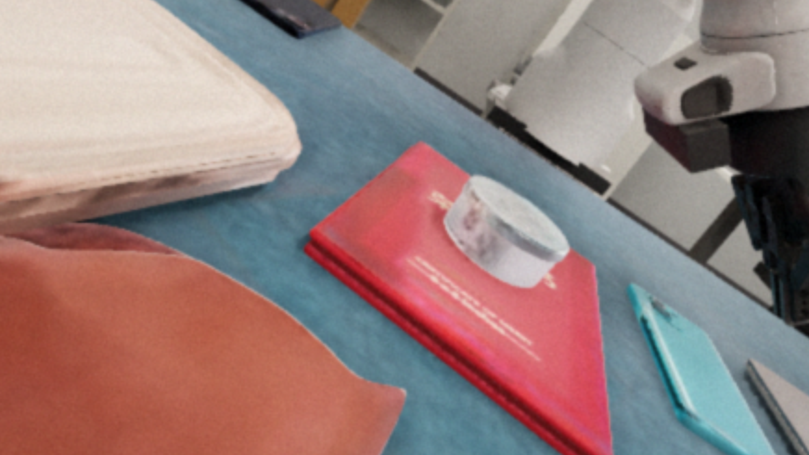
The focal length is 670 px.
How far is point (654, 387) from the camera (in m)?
0.384
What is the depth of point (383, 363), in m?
0.247
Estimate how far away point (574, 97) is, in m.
0.777
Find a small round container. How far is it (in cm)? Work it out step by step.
Position in the image: (513, 260)
Edge pixels: (448, 211), (539, 281)
Size in the image = √((539 - 448)² + (281 - 211)²) = 115 px
True size ≈ 6.2 cm
Distance from the camera = focal length × true size / size in the image = 670 × 6.2 / 115 = 36.1 cm
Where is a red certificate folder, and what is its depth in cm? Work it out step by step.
Position in the image: (550, 329)
Edge pixels: (360, 189), (606, 382)
Size in the image = √((606 - 360)² + (382 - 189)²) = 313 px
True size ≈ 15.4 cm
Distance from the camera = focal length × true size / size in the image = 670 × 15.4 / 313 = 33.0 cm
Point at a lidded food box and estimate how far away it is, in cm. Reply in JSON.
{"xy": [62, 203], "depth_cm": 18.2}
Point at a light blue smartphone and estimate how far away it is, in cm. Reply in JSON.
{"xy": [706, 405], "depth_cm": 38.5}
